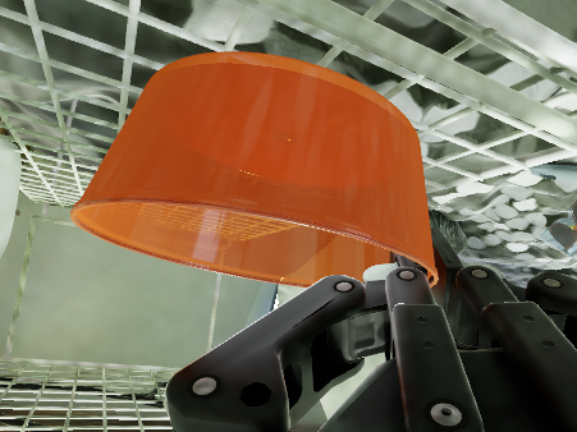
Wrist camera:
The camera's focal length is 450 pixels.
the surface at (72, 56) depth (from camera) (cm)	46.4
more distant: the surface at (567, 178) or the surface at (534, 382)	surface at (567, 178)
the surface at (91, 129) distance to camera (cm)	69.4
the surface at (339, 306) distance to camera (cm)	11.0
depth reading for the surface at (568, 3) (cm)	26.8
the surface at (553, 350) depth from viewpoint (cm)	7.9
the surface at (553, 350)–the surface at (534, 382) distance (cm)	0.9
